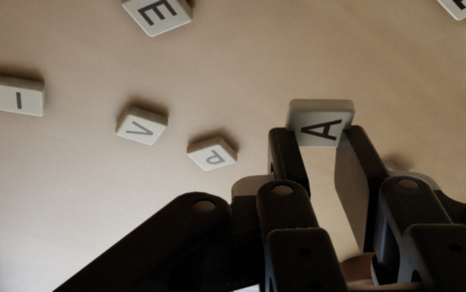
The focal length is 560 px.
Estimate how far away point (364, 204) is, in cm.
14.1
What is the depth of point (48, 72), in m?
0.224
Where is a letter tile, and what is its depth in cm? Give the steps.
Pixel: (309, 118)
Edge pixels: (285, 122), (351, 123)
Span in the image = √((351 - 285)² + (123 - 122)²) = 66 px
Actual span ≈ 1.9 cm
Distance = focal length × actual span / span in the image = 560 × 1.9 / 66 = 16.1 cm
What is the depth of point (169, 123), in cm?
25.2
